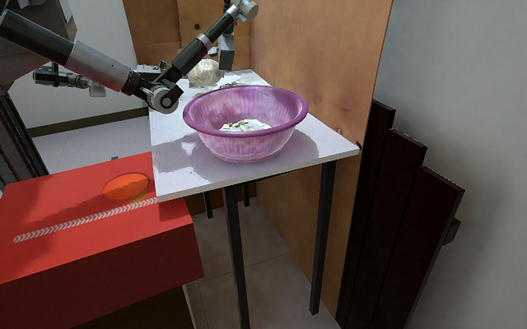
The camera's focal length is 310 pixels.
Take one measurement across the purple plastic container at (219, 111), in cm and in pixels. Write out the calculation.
Actual span ≈ 26.0 cm
Opposite edges: (186, 124), (297, 124)
Apparent span = 297 − 186 = 111 px
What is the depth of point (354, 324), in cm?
113.2
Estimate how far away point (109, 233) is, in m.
0.67
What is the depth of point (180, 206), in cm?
73.2
